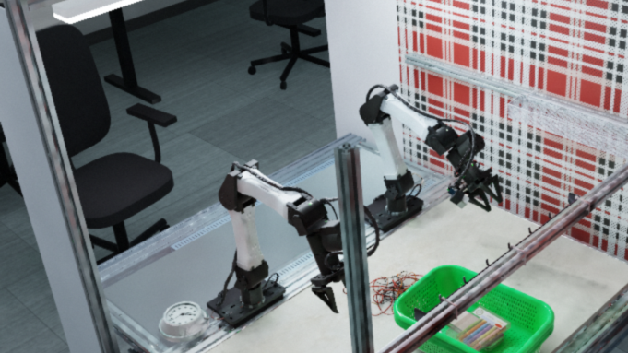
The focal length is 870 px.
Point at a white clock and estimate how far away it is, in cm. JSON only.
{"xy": [180, 321], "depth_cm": 240.4}
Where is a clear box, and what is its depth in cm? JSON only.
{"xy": [477, 325], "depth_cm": 227.5}
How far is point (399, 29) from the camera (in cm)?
297.8
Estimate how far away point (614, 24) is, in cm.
236.5
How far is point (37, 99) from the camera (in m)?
2.078
